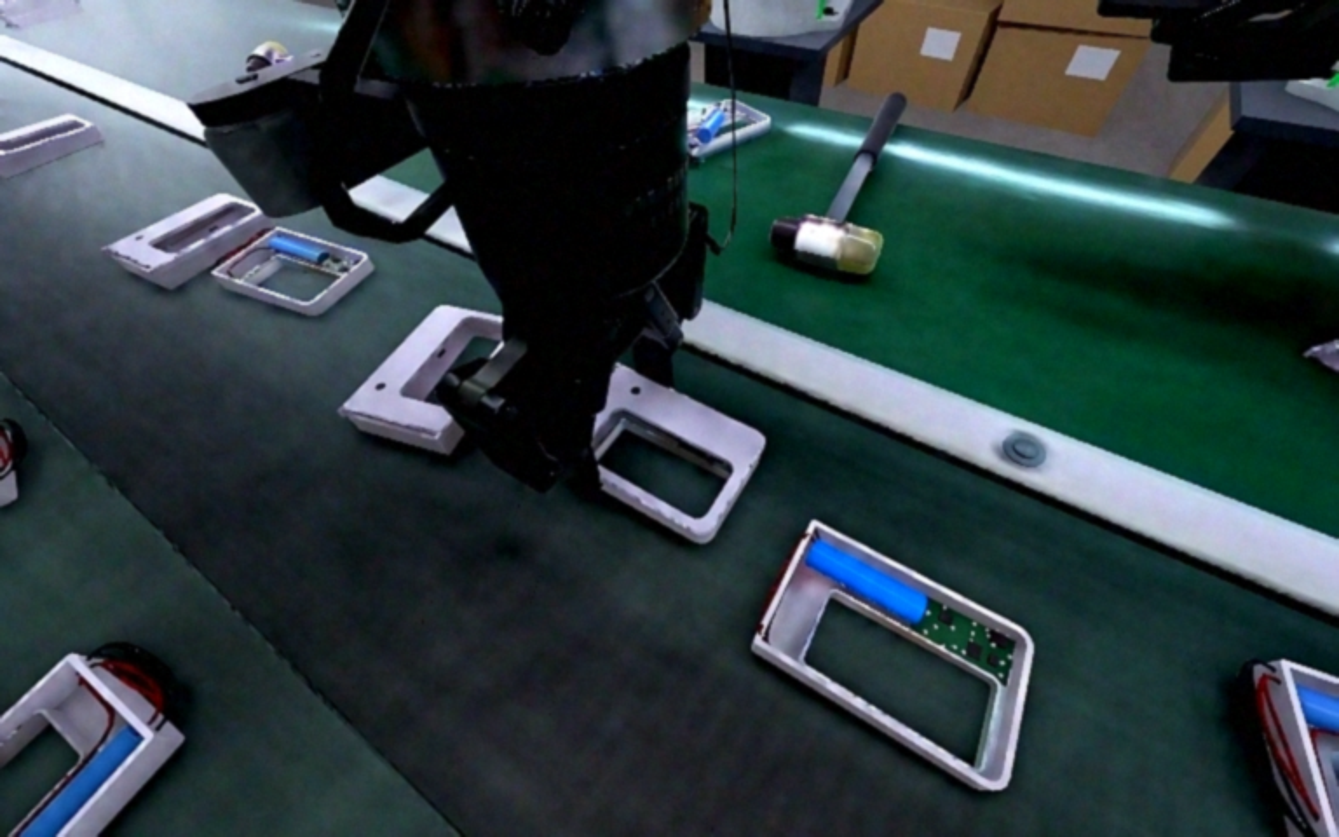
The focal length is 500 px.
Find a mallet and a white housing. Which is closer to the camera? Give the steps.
Mallet: pixel (830, 234), depth ≈ 33.0 cm
White housing: pixel (825, 557), depth ≈ 22.3 cm
Depths: 22.3 < 33.0
Answer: white housing
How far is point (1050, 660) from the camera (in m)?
0.206
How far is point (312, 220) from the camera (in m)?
0.434
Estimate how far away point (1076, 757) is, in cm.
18.6
